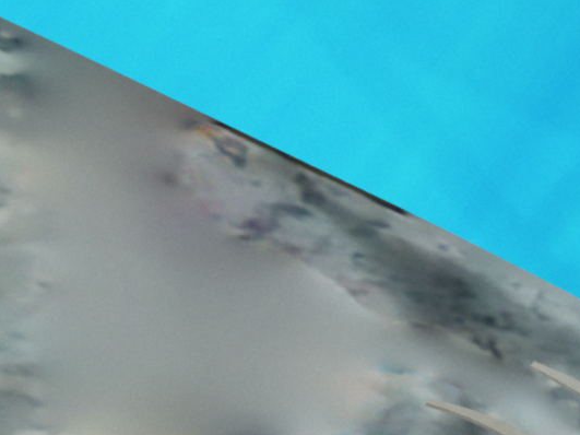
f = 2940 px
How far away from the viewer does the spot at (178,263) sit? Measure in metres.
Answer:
0.67 m.
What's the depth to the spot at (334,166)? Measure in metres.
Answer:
1.97 m.
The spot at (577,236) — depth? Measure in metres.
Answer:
1.96 m.
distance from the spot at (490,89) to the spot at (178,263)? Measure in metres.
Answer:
1.42 m.
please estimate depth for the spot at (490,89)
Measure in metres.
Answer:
2.07 m.
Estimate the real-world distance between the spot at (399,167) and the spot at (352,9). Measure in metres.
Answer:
0.18 m.
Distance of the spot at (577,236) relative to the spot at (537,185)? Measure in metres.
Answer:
0.06 m.
